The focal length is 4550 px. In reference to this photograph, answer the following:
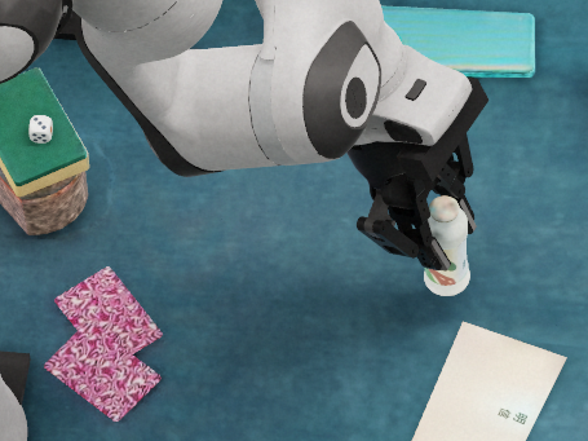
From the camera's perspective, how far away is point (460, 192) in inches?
147.56

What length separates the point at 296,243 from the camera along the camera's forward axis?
3887mm

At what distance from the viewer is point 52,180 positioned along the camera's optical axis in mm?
3831

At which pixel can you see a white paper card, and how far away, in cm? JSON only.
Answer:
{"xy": [507, 397], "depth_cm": 379.0}

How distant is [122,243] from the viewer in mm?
3895

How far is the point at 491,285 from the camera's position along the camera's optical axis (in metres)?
3.855

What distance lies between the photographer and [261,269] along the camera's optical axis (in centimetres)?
387.4

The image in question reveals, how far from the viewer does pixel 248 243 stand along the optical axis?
12.760 feet

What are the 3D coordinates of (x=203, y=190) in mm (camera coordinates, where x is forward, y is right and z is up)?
(3921, -78, 26)

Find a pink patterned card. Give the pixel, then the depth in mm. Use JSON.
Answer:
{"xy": [110, 294], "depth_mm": 3865}

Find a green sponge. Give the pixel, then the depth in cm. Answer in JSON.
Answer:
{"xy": [52, 164], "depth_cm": 381.6}

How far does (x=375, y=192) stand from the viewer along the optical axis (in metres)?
3.690

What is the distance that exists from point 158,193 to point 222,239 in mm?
75

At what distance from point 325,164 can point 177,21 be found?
2.059 feet

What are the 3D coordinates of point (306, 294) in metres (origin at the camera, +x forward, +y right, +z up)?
(3.858, 0.011, -0.062)
